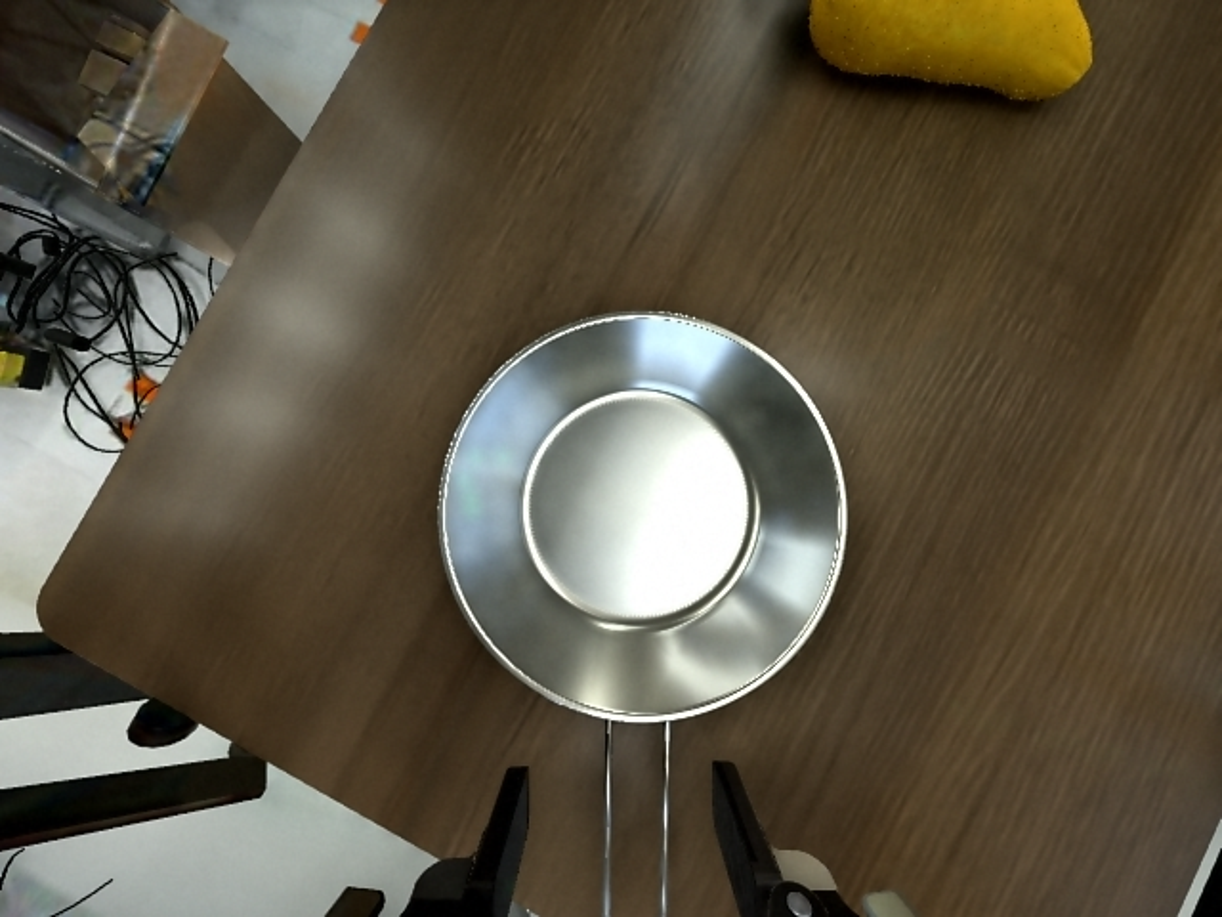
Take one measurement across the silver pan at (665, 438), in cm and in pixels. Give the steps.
Actual span ≈ 12.5 cm
Edges: (509, 670), (847, 512)
Apparent span = √((847 - 509)² + (670 - 512)²) = 373 px
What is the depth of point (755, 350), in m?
0.130
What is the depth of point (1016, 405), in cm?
15.4
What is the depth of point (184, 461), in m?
0.154
